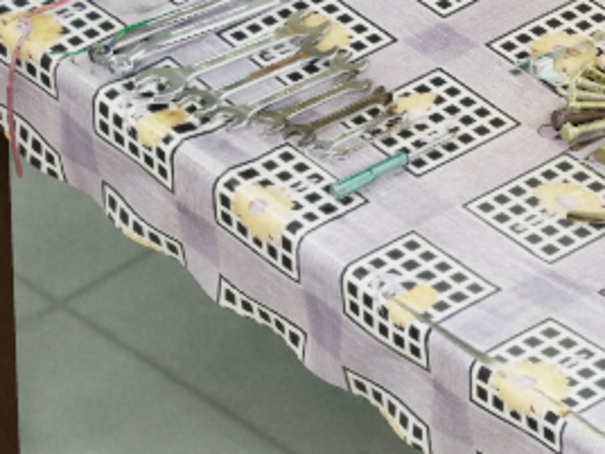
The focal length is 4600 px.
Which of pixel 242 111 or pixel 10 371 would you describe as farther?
pixel 10 371

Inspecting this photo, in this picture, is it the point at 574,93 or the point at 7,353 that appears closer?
the point at 574,93

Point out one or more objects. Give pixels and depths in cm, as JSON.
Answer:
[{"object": "teal screwdriver", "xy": [355, 181], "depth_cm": 417.4}]

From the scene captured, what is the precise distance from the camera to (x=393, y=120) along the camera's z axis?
14.020ft

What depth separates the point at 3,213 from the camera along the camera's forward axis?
15.304ft

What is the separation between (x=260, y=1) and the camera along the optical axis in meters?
4.416

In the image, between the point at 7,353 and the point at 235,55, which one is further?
the point at 7,353

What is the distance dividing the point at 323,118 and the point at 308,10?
0.572ft

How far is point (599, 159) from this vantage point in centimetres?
422.0

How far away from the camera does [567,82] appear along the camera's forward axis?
432.5 cm

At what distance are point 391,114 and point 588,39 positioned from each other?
229mm

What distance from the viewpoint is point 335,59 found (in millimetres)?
4343

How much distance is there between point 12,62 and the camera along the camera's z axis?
14.354 feet

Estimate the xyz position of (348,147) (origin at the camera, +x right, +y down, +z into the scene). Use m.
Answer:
(0.043, -0.073, 4.234)

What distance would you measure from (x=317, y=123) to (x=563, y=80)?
24.4 centimetres

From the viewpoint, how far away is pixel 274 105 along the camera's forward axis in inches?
168.88

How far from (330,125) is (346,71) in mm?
82

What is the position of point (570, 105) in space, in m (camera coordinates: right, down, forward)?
(0.248, -0.113, 4.273)
